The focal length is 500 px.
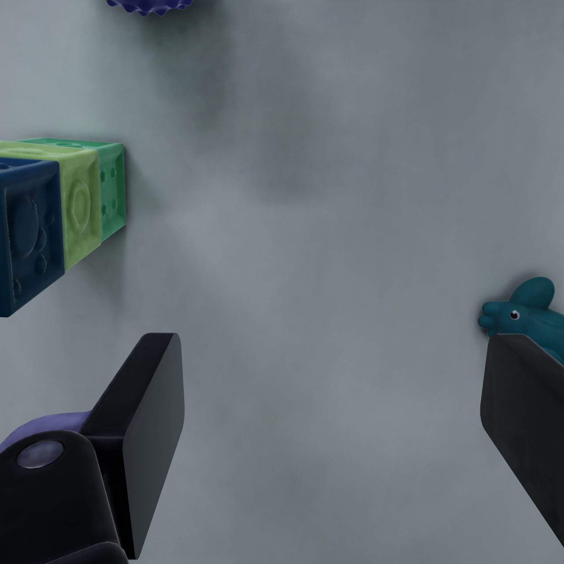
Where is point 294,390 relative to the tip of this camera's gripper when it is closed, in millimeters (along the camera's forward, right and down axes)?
(269, -1, 65)

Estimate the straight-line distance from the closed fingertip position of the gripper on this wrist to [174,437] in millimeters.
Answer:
37

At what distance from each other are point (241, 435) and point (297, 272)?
0.140 metres

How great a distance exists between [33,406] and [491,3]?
42.0 cm

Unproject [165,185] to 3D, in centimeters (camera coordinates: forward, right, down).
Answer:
(33.2, -7.7, -6.4)

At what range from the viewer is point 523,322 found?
0.331 m

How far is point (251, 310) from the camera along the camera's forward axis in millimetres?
360

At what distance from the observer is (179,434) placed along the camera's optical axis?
0.339 ft

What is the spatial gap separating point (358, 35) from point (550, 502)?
0.952ft

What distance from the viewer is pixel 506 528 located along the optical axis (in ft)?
1.385

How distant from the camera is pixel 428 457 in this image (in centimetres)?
40.0

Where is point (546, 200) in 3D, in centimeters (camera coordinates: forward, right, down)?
(33.6, 17.7, -5.5)

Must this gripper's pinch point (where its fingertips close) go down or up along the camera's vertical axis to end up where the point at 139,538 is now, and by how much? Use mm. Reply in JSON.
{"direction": "down", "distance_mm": 21}

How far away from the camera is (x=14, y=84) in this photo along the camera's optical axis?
0.312 metres

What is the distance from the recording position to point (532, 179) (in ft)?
1.086

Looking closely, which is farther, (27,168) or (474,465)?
(474,465)

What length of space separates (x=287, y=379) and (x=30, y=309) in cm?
19.3

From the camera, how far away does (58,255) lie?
0.754 feet

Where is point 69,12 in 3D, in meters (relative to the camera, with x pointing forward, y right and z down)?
(0.299, -0.127, -0.161)

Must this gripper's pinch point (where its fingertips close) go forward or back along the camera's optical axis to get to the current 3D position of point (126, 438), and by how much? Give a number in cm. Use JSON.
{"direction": "back", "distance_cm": 4.2}

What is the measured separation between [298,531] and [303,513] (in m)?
0.020

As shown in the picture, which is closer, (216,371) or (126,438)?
(126,438)

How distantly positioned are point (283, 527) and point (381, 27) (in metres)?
0.384

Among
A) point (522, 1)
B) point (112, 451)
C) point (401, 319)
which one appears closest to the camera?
point (112, 451)

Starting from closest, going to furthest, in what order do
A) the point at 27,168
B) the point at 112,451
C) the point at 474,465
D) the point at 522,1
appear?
the point at 112,451, the point at 27,168, the point at 522,1, the point at 474,465

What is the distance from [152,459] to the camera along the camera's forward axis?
8.3 cm
